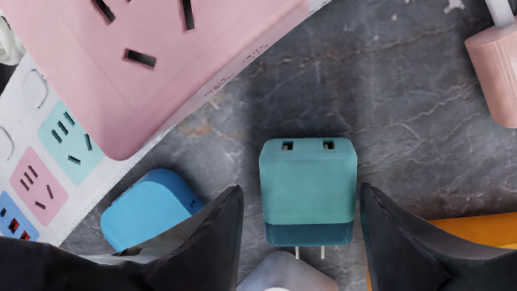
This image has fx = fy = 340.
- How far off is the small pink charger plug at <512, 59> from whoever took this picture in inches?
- 4.8 inches.
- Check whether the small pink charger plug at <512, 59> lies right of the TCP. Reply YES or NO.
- YES.
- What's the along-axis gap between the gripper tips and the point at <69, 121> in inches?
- 0.5 inches.
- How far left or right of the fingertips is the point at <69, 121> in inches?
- 4.0 inches to the left.
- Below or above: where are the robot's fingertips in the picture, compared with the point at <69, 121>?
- Below.
